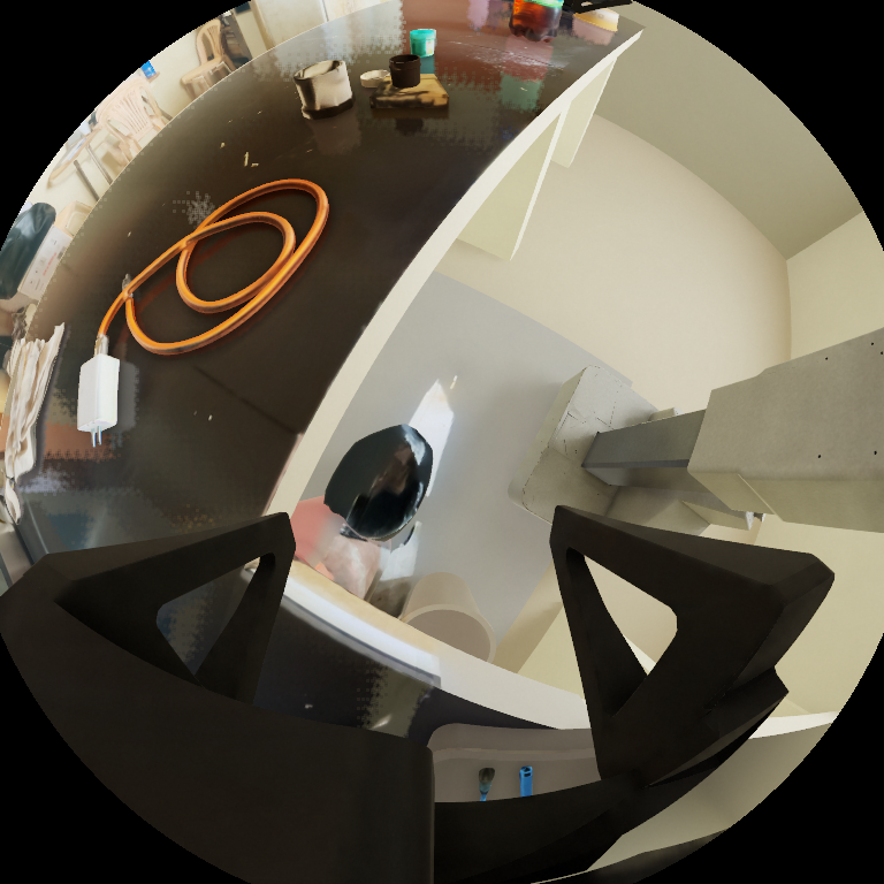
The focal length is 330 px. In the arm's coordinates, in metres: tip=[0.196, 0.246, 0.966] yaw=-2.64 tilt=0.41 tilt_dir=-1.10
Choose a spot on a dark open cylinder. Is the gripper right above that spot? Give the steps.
Dark open cylinder: at (401, 70)
Where the gripper would land: (436, 471)
Gap right in the image ≈ -0.032 m
Gap up in the image ≈ 0.404 m
Image right, in the arm's axes = (cos(yaw), sin(yaw)) = (cos(-2.64), sin(-2.64)) = (-0.877, -0.481)
Image up, in the arm's axes = (-sin(yaw), cos(yaw)) = (0.481, -0.877)
Move = gap right * image right + gap up * image up = -0.032 * (-0.877, -0.481) + 0.404 * (0.481, -0.877) = (0.222, -0.339) m
Target = tip + move = (0.196, 0.246) + (0.222, -0.339) = (0.418, -0.093) m
Length of the move = sqrt(0.222^2 + (-0.339)^2) = 0.405 m
Lined up (within 0.02 m)? 0.405 >= 0.02, so no
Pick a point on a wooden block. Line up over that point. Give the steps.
Wooden block: at (433, 89)
Where the gripper would land: (436, 471)
Gap right in the image ≈ 0.001 m
Gap up in the image ≈ 0.402 m
Image right, in the arm's axes = (cos(yaw), sin(yaw)) = (cos(-2.64), sin(-2.64)) = (-0.877, -0.481)
Image up, in the arm's axes = (-sin(yaw), cos(yaw)) = (0.481, -0.877)
Move = gap right * image right + gap up * image up = 0.001 * (-0.877, -0.481) + 0.402 * (0.481, -0.877) = (0.192, -0.353) m
Target = tip + move = (0.196, 0.246) + (0.192, -0.353) = (0.388, -0.107) m
Length of the move = sqrt(0.192^2 + (-0.353)^2) = 0.402 m
Already lined up (within 0.02 m)? 0.402 >= 0.02, so no
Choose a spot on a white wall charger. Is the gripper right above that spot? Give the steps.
White wall charger: at (97, 368)
Where the gripper would land: (436, 471)
Gap right in the image ≈ -0.288 m
Gap up in the image ≈ 0.095 m
Image right, in the arm's axes = (cos(yaw), sin(yaw)) = (cos(-2.64), sin(-2.64)) = (-0.877, -0.481)
Image up, in the arm's axes = (-sin(yaw), cos(yaw)) = (0.481, -0.877)
Move = gap right * image right + gap up * image up = -0.288 * (-0.877, -0.481) + 0.095 * (0.481, -0.877) = (0.298, 0.055) m
Target = tip + move = (0.196, 0.246) + (0.298, 0.055) = (0.494, 0.301) m
Length of the move = sqrt(0.298^2 + 0.055^2) = 0.303 m
Lined up (within 0.02 m)? 0.303 >= 0.02, so no
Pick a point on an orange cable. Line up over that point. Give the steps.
Orange cable: at (274, 283)
Where the gripper would land: (436, 471)
Gap right in the image ≈ -0.107 m
Gap up in the image ≈ 0.143 m
Image right, in the arm's axes = (cos(yaw), sin(yaw)) = (cos(-2.64), sin(-2.64)) = (-0.877, -0.481)
Image up, in the arm's axes = (-sin(yaw), cos(yaw)) = (0.481, -0.877)
Move = gap right * image right + gap up * image up = -0.107 * (-0.877, -0.481) + 0.143 * (0.481, -0.877) = (0.163, -0.074) m
Target = tip + move = (0.196, 0.246) + (0.163, -0.074) = (0.359, 0.172) m
Length of the move = sqrt(0.163^2 + (-0.074)^2) = 0.179 m
Already lined up (within 0.02 m)? 0.179 >= 0.02, so no
